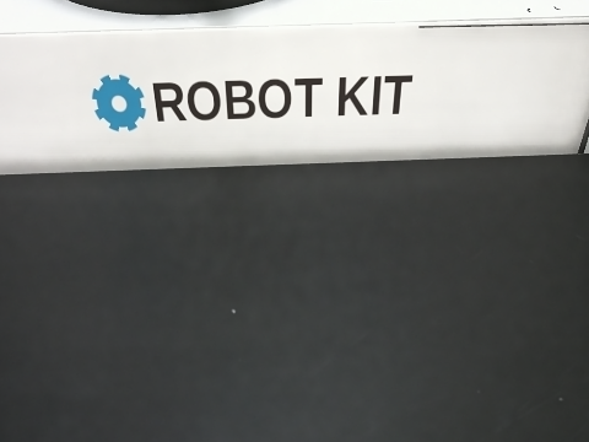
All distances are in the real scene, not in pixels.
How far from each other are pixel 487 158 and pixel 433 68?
0.069 metres

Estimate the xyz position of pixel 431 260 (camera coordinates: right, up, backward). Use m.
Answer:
(0.076, -0.022, -0.472)

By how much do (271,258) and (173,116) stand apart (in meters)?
0.123

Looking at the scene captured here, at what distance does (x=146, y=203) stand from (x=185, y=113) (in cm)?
6.4

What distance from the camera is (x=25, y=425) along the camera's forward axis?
39.1 cm

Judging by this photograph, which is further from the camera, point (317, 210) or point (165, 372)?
point (317, 210)

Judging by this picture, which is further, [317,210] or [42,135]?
[42,135]

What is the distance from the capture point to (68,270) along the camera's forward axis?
46.8cm

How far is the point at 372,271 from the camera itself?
0.466 meters

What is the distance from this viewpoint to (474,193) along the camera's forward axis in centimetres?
51.6

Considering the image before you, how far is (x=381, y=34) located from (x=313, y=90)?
0.054m

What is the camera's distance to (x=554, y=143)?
0.561 meters

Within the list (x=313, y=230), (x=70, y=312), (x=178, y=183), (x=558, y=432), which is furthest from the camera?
(x=178, y=183)

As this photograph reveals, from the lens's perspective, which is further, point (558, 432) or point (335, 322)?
point (335, 322)

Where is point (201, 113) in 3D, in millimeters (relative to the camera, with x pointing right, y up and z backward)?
(-58, 67, -534)

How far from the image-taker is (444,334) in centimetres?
43.2

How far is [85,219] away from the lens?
50.0 cm

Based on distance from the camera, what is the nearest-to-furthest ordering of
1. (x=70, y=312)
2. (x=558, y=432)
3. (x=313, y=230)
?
(x=558, y=432) < (x=70, y=312) < (x=313, y=230)

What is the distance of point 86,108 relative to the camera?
1.732ft

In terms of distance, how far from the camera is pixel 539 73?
0.526 m

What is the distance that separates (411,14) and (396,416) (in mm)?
241

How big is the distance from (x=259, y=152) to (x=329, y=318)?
0.155m

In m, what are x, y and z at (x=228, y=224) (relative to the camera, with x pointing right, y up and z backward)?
(-0.038, -0.002, -0.496)
